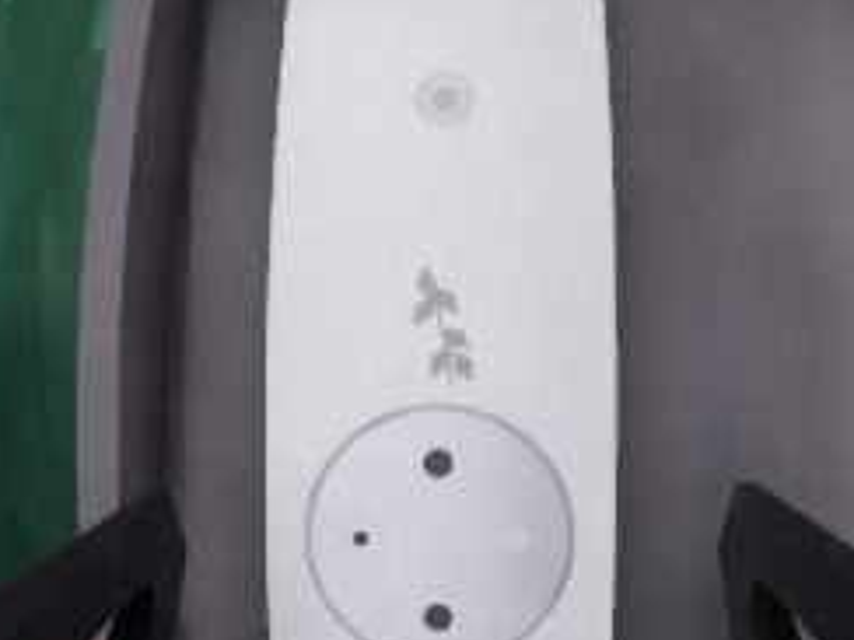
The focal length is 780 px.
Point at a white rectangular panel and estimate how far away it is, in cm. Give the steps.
Pixel: (379, 386)
Edges: (266, 333), (616, 333)
Size in pixels = 616 − 266 = 350 px
True size ≈ 7.1 cm
Distance from the camera = focal length × true size ÷ size in pixels = 780 × 7.1 ÷ 350 = 15.8 cm
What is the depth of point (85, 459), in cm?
13.5
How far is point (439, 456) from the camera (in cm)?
15.3
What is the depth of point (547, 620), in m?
0.152
